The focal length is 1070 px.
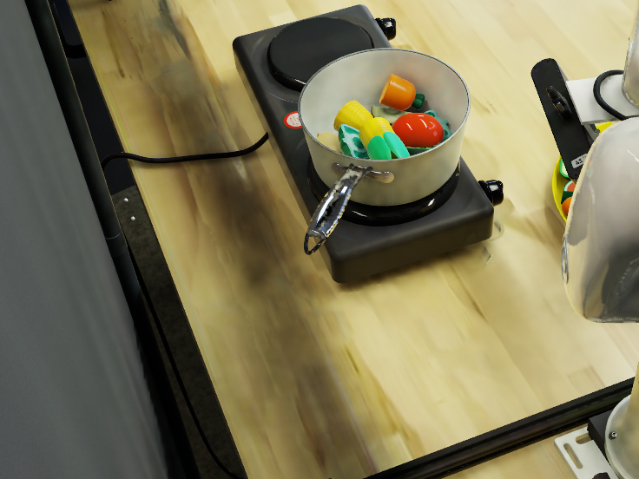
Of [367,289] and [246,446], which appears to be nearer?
[246,446]

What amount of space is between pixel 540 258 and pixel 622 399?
0.692 ft

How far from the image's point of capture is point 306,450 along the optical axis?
1.050 metres

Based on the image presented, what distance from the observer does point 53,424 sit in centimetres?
43.8

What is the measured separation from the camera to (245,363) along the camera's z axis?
3.700 ft

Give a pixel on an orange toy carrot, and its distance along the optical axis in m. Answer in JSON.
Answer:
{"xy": [397, 98], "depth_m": 1.205}

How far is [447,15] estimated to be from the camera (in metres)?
1.505

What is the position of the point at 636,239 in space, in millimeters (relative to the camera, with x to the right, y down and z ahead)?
(203, 0, 684)

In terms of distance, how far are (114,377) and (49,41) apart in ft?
1.202

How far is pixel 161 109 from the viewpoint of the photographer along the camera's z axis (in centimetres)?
141.7

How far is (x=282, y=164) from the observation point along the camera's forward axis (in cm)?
127.7

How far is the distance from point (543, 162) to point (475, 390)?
0.343 meters

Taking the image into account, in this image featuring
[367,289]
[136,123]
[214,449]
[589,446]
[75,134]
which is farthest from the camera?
[214,449]

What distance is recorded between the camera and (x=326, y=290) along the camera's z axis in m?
1.186

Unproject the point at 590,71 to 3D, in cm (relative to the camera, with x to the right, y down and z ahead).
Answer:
(35.4, -21.9, 139.8)

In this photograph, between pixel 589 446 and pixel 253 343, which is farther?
pixel 253 343

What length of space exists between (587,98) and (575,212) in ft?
1.052

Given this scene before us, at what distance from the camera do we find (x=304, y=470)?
1.036m
